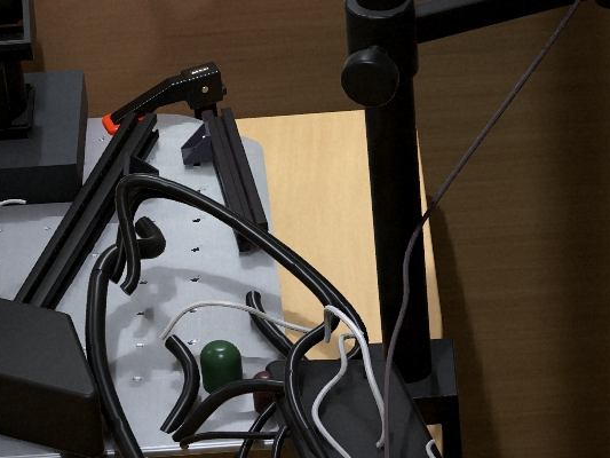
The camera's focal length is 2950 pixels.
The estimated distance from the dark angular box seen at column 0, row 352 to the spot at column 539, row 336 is 0.72 m.
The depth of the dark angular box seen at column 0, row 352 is 2.12 m.
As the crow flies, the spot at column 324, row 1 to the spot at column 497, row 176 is 0.23 m.
